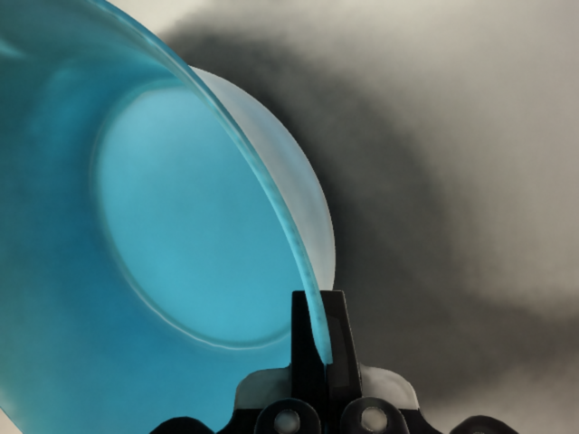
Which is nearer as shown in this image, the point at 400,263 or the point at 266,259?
the point at 400,263

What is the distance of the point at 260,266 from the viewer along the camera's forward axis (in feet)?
0.619

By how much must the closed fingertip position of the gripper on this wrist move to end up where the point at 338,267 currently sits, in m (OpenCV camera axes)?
(0.011, -0.010, 0.042)

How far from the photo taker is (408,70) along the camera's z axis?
0.139 meters

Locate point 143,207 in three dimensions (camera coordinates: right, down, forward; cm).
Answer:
(-6.5, -0.4, 20.9)

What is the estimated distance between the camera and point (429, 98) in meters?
0.139

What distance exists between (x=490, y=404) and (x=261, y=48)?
0.147 metres

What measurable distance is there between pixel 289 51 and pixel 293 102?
17mm

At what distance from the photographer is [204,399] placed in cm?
19.5

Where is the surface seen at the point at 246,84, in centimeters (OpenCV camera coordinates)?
(-1.5, -4.7, 16.6)

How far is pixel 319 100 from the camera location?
0.156 m

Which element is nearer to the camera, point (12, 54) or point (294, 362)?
point (294, 362)

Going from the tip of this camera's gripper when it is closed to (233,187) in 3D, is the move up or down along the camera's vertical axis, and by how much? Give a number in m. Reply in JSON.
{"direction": "up", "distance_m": 0.040}

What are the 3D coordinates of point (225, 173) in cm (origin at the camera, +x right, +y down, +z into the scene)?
(-2.5, -1.7, 18.1)

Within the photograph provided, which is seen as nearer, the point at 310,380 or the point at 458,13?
the point at 310,380

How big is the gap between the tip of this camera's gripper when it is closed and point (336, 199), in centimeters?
4.8

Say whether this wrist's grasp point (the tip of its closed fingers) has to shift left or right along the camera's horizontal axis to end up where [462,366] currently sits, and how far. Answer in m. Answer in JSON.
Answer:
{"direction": "right", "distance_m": 0.053}

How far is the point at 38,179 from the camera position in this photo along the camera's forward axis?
0.200 meters

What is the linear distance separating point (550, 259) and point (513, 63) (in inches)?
2.27

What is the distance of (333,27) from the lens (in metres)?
0.145

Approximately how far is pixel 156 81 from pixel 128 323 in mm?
114

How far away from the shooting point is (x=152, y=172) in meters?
0.199

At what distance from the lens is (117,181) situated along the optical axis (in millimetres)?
211

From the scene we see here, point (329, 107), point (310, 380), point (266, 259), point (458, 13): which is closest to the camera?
point (310, 380)

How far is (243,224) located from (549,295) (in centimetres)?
10.8

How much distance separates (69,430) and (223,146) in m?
0.132

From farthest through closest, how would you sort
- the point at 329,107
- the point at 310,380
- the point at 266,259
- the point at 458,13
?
1. the point at 266,259
2. the point at 329,107
3. the point at 458,13
4. the point at 310,380
